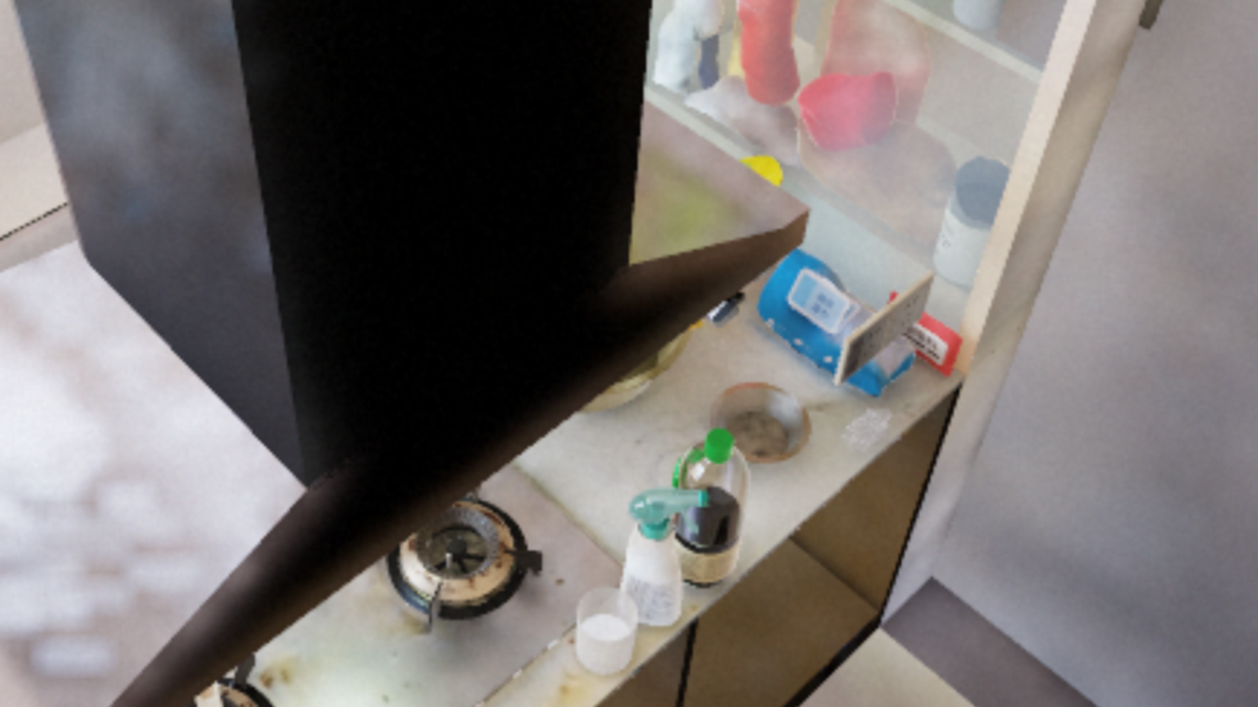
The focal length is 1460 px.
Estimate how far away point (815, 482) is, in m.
2.08
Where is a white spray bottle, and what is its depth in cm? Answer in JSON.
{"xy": [653, 572], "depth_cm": 183.2}
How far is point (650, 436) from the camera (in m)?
2.14
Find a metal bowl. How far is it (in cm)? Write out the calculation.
Pixel: (766, 407)
Endpoints: (727, 388), (796, 452)
Apparent size = √((796 − 727)² + (452 − 388)²) = 94 px
Physical size ≈ 13.7 cm
Depth = focal length × physical size ÷ apparent size = 1460 × 13.7 ÷ 94 = 212.8 cm
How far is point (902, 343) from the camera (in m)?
2.20
